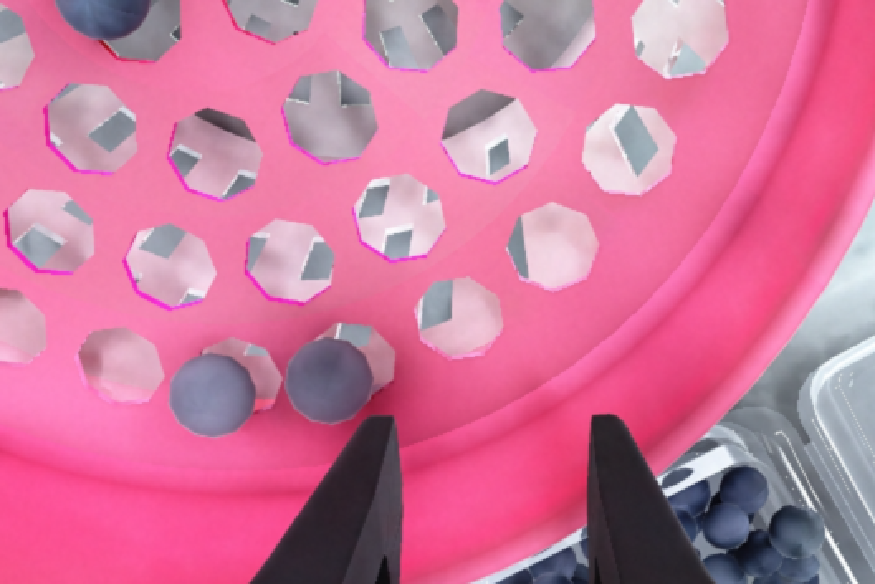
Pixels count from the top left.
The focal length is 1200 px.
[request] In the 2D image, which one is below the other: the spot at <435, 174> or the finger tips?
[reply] the finger tips
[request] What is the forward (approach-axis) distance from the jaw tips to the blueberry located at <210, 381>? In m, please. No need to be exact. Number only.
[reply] 0.04
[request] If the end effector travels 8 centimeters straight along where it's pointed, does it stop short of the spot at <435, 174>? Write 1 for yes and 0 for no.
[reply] 0
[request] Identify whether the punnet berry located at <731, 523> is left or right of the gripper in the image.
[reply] right
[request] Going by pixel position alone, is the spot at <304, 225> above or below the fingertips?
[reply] above
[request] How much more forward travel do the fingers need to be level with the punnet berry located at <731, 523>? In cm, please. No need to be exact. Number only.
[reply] 11
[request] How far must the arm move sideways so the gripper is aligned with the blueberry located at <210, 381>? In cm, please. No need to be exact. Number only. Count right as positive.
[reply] -4
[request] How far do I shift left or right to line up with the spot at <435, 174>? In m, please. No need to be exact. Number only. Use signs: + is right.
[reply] -0.01
